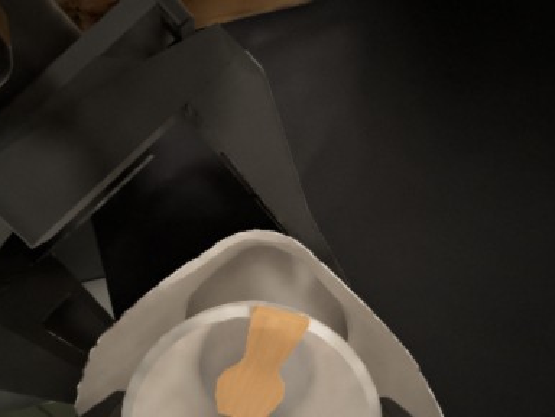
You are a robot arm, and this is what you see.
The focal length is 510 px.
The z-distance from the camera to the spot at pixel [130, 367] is 14.4 centimetres.
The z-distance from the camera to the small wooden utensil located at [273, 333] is 10.0 centimetres.
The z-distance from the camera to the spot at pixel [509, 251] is 21.6 centimetres.
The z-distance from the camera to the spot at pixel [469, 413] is 21.2 centimetres.
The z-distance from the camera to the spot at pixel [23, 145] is 11.8 centimetres.
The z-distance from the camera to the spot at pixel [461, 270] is 21.5 centimetres.
